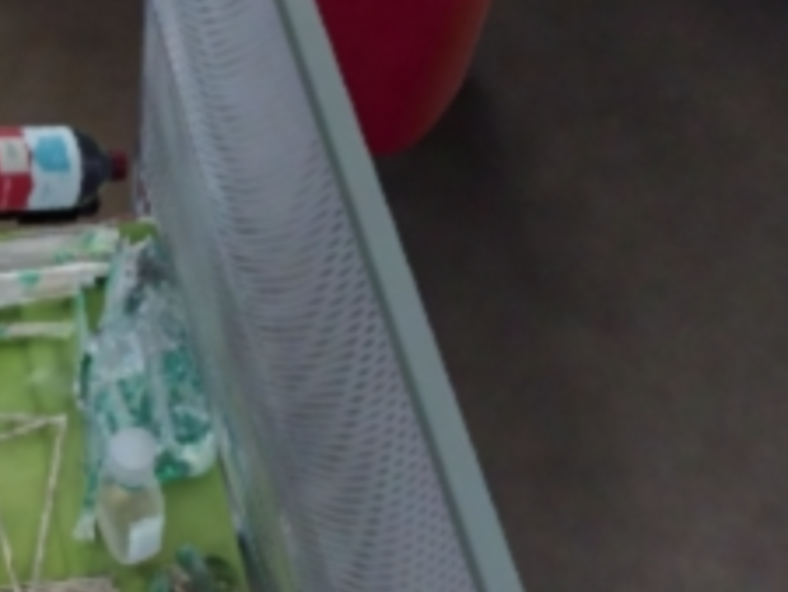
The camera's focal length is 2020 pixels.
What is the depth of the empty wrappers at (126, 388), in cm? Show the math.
Actual span ≈ 11.6 cm
Endpoints: (77, 388), (203, 388)
Apparent span = 203 - 77 = 126 px
Depth = focal length * actual span / apparent span = 2020 * 11.6 / 126 = 186.0 cm
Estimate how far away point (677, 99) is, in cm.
317.6
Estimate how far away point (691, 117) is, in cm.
316.4
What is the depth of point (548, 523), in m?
2.759
